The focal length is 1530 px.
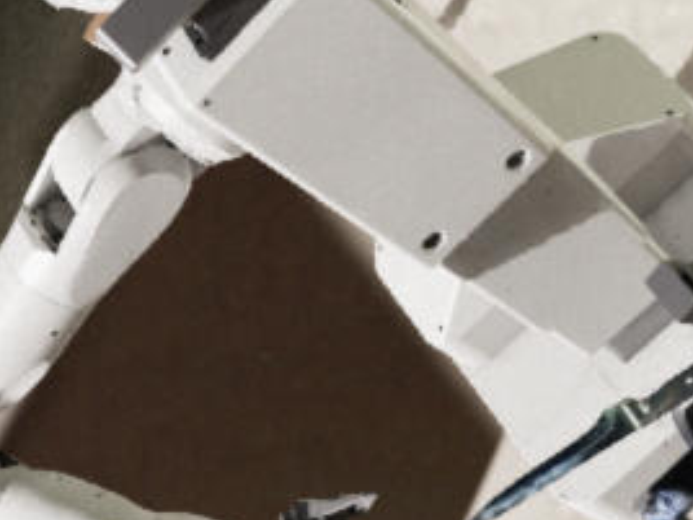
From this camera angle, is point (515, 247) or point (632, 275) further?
point (632, 275)

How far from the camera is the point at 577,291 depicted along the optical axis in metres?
1.918

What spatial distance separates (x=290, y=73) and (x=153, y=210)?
23.5 centimetres

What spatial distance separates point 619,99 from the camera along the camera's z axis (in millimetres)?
2109

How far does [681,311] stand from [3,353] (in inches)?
30.18

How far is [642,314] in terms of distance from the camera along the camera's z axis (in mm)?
2059

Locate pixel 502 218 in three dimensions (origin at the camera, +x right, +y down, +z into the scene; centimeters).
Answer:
(17.6, -4.6, 175.0)

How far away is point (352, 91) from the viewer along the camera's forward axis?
1.417m

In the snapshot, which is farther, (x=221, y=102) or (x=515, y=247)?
(x=515, y=247)

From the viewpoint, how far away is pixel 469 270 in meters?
1.784

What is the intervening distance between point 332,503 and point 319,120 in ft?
1.162

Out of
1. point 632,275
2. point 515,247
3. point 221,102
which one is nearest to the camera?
point 221,102

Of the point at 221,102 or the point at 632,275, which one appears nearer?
the point at 221,102

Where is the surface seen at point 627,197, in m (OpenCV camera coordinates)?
(0.382, -0.083, 2.132)

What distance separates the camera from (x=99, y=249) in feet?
4.950

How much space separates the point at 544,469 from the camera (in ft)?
3.836

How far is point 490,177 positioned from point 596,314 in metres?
0.445

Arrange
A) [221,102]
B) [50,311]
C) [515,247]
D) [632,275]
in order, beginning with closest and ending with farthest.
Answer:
[221,102]
[50,311]
[515,247]
[632,275]

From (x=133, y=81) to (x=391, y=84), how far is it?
0.245 metres

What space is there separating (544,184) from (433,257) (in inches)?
7.41

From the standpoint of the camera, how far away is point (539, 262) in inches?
72.42

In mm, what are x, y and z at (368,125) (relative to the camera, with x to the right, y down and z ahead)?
(20, -126, 1456)

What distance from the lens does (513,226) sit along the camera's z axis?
1.768 metres
